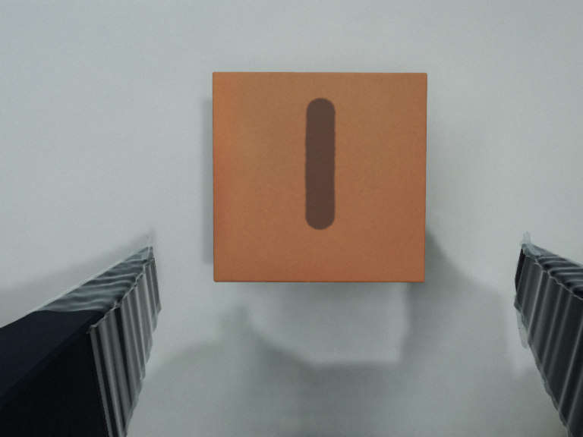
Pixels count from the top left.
Between the orange letter block at (356,218) and point (449,137), the object deeper in the scene is point (449,137).
Looking through the camera, point (90,203) is about 8.3 inches away.
A straight line from point (377,305) to the orange letter block at (356,218) would be 2.3 inches long.
